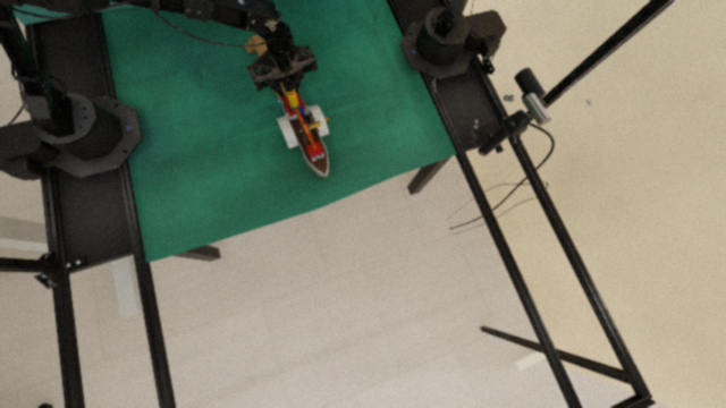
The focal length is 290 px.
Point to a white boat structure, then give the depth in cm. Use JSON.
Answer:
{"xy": [292, 143], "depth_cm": 70.4}

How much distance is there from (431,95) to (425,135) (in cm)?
11.8

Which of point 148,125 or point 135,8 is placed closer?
point 148,125

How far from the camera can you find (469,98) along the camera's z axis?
838mm

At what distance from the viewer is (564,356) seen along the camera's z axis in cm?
86.3

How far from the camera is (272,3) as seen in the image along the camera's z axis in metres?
0.546

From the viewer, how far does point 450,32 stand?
767 mm

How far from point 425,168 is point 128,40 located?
104.2cm

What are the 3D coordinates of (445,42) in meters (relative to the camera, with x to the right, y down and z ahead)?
(0.214, -0.421, 0.757)

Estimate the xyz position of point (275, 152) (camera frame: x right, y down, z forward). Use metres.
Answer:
(-0.226, -0.133, 0.748)

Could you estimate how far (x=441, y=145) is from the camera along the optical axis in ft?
2.573

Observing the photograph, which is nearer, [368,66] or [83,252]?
[83,252]

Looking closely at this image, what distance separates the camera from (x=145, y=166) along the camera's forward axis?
71.0 centimetres

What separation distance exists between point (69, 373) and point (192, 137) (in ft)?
1.807

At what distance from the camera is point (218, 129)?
2.465 ft

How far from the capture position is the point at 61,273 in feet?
2.038

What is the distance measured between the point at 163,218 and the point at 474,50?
94.8 centimetres
